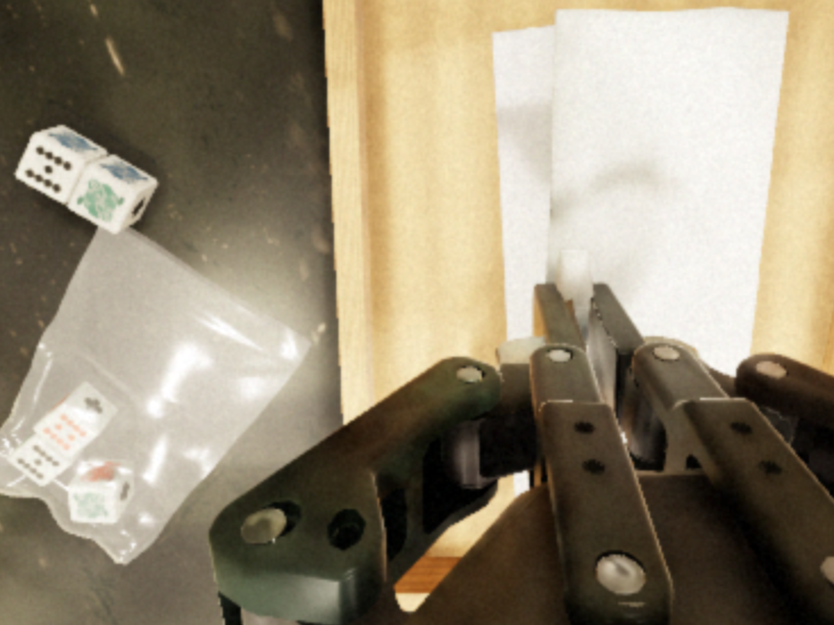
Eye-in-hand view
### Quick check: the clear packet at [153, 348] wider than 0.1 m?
No.

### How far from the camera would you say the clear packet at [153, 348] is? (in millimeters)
Around 210 mm.

